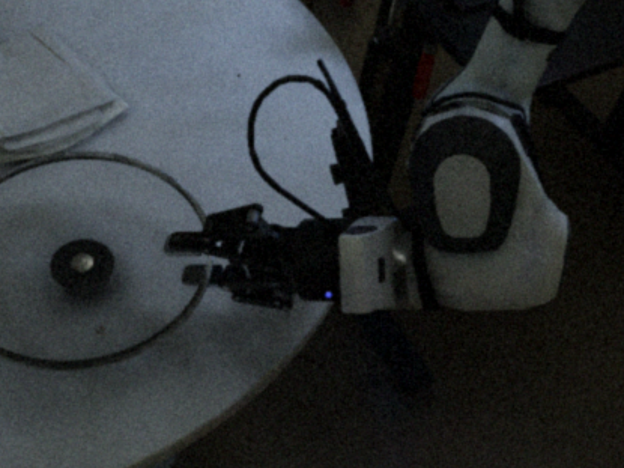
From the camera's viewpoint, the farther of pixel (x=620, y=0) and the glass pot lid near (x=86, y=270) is pixel (x=620, y=0).
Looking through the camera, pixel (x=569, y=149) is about 207.9 centimeters away.
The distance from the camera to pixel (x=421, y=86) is 113.2 centimeters.
